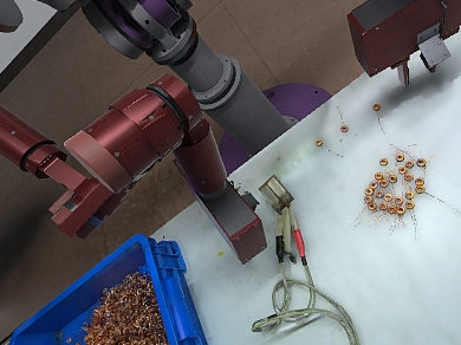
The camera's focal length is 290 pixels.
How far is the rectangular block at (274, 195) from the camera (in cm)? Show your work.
Actual span ≈ 4.3 cm
Endpoints: (267, 201), (284, 187)
Span in pixels = √((284 - 267)² + (201 - 187)²) = 22 px
Distance = focal length · actual span / span in pixels = 290 · 4.3 / 22 = 56.7 cm
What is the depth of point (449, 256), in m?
0.407
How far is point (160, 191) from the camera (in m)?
1.746
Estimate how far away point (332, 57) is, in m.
1.481
